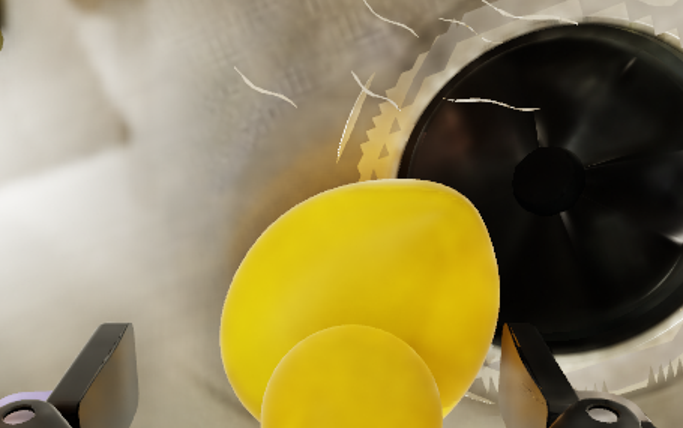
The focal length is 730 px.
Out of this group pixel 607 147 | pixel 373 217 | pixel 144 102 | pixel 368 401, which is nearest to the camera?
pixel 368 401

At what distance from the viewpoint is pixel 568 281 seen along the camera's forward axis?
0.669ft

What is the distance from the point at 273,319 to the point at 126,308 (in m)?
0.050

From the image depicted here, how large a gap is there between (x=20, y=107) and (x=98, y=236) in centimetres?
3.6

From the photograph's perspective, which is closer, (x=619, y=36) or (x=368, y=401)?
(x=368, y=401)

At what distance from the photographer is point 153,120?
0.175 metres

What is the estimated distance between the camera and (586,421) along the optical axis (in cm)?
11.8

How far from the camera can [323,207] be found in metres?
0.159

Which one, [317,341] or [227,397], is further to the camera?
[227,397]

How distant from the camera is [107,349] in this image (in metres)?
0.148

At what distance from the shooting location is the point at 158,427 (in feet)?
0.658

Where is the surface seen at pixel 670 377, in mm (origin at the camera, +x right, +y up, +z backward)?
(88, -44, -194)

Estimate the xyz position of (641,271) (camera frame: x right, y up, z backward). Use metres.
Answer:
(0.082, -0.016, -0.200)

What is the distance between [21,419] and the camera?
11.9 centimetres

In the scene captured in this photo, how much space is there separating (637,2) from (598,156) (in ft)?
0.149

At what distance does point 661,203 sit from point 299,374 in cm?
11.6

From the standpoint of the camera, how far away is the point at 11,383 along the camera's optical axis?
196 millimetres
